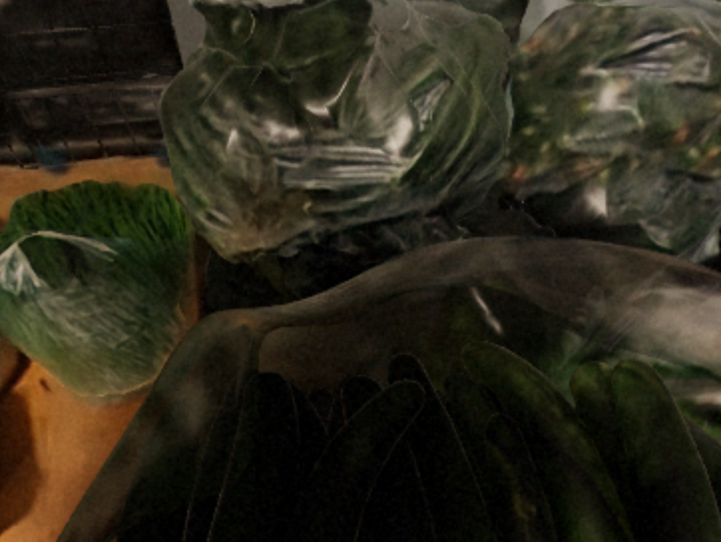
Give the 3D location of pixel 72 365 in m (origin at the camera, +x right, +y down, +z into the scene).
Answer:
(-0.614, 0.205, 0.911)

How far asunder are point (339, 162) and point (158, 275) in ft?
2.068

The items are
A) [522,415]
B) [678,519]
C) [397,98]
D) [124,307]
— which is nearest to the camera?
[678,519]

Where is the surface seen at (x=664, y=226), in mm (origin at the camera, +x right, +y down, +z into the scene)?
(444, -59, 703)

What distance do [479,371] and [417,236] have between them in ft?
1.128

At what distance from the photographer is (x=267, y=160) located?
530 millimetres

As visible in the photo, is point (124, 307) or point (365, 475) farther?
point (124, 307)

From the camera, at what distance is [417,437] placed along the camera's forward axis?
28.7cm

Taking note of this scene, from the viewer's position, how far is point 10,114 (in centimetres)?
156.8

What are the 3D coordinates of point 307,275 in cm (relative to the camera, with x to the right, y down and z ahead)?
(-7.8, 1.2, 64.0)

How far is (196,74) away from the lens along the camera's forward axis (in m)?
0.575

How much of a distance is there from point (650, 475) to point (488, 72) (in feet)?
1.880

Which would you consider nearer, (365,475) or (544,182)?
(365,475)

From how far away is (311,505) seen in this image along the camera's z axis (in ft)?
0.695

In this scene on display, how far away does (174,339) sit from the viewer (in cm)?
102.7

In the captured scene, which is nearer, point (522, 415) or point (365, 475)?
point (365, 475)

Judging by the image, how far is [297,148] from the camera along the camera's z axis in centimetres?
52.4

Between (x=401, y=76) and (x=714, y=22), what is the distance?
51.9 centimetres

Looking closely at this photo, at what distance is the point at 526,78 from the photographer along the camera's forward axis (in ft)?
2.436

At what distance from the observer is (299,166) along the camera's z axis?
1.738 feet

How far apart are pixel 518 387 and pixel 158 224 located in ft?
3.019

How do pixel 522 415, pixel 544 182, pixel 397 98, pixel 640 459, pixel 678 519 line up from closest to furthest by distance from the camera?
pixel 678 519
pixel 640 459
pixel 522 415
pixel 397 98
pixel 544 182

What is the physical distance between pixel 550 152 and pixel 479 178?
0.535ft
